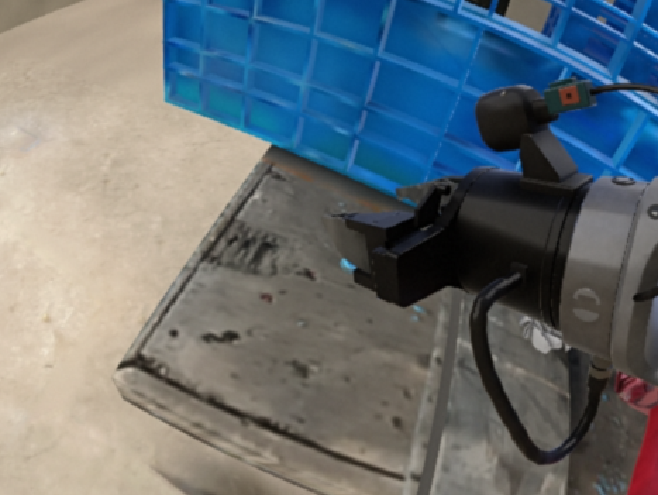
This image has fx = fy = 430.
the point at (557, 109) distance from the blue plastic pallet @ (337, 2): 20.4 cm
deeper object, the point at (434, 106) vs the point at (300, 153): The point at (300, 153)
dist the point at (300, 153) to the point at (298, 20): 11.9 cm
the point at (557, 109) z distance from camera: 16.0 cm
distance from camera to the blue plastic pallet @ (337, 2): 29.3 cm
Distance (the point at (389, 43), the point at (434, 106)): 6.0 cm
